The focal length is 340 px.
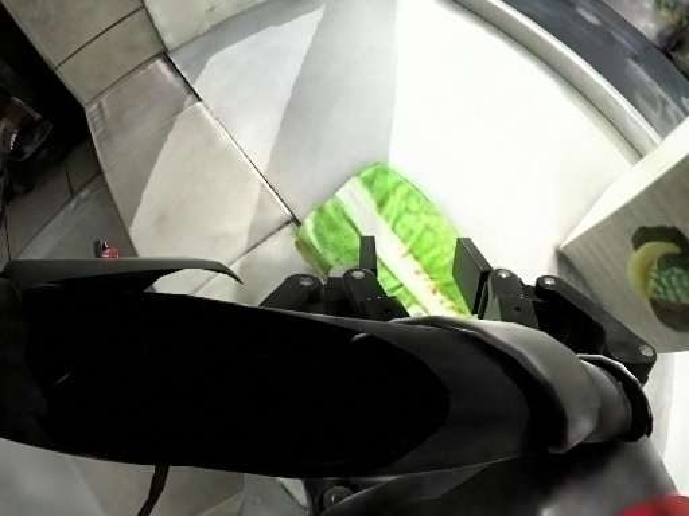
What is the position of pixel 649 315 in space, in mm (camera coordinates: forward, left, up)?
(150, -195, -37)

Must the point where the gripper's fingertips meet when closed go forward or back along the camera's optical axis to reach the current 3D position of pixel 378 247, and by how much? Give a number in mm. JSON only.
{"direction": "forward", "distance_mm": 23}

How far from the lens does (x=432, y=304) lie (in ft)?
0.586

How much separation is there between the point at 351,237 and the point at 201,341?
17.3 cm

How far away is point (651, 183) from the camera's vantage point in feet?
0.364

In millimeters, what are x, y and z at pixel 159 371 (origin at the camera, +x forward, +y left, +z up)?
(20, 13, -8)

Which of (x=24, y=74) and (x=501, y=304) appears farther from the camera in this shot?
(x=24, y=74)

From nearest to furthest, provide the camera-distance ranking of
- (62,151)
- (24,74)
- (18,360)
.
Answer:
(18,360)
(24,74)
(62,151)

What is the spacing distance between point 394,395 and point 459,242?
0.467 ft

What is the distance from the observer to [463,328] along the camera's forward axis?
0.020m

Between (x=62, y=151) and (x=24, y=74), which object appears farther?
(x=62, y=151)

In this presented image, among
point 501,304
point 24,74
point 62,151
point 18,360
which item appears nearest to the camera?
point 18,360

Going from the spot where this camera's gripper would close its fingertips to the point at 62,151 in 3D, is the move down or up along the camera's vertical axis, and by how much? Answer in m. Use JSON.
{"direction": "up", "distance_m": 0.152}

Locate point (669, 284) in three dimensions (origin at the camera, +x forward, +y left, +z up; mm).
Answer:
(126, -183, -15)

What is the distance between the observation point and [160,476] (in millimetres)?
89

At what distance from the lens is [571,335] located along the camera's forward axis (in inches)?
3.92

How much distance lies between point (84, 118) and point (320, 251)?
0.423m

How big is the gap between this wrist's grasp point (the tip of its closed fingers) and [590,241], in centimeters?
12.1

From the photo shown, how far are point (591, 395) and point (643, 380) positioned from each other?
3.60 inches

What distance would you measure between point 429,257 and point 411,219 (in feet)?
0.084

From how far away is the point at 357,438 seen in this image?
0.020 metres

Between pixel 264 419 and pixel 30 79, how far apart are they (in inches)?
18.69

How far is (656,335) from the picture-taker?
5.89 inches

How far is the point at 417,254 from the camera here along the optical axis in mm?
186

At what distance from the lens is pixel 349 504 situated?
1.58 inches

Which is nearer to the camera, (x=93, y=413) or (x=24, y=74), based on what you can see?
(x=93, y=413)

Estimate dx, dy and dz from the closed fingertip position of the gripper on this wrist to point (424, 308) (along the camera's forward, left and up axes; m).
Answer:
(0.012, -0.010, -0.029)
